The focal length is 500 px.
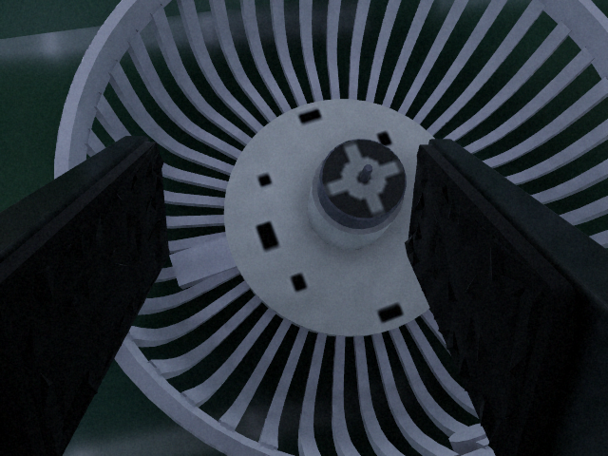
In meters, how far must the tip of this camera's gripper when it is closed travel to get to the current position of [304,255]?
0.08

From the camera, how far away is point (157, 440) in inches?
6.40

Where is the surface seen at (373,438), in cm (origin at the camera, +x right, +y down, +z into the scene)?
(2.0, 6.0, 14.5)

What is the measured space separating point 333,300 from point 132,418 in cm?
7.6

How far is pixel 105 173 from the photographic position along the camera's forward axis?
7.0 centimetres

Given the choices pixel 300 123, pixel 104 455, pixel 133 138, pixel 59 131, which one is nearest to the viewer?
pixel 133 138

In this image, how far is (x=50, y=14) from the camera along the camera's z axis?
203mm

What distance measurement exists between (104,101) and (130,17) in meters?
0.02

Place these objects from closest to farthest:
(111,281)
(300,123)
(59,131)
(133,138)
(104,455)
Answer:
(111,281) < (133,138) < (59,131) < (104,455) < (300,123)

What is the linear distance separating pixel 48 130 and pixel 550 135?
0.18 meters

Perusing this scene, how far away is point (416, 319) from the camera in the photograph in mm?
177

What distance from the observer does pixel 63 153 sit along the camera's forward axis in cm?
12.2

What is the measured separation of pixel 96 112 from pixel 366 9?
0.340ft

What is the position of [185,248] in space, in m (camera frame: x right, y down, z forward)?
(-0.041, 0.007, 0.174)

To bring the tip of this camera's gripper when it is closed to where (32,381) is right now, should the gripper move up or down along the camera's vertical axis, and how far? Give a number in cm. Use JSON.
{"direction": "down", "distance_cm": 1.9}

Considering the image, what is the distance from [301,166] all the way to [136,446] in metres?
0.11

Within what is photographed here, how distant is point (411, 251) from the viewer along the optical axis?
9.2cm

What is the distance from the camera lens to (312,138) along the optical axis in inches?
7.24

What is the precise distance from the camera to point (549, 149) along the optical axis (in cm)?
19.8

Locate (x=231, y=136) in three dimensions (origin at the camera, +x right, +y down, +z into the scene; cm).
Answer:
(-2.7, -3.4, 18.9)

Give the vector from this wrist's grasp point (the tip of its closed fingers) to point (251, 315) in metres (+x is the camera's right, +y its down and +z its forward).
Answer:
(-0.015, 0.035, 0.082)

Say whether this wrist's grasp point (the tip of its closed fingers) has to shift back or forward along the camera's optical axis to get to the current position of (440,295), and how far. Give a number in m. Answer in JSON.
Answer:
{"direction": "back", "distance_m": 0.020}

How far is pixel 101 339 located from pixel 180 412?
53 mm

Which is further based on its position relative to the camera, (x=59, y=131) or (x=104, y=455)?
(x=104, y=455)

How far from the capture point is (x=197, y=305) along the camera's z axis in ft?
0.57

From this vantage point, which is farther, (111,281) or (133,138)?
(133,138)

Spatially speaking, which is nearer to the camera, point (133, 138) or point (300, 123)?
point (133, 138)
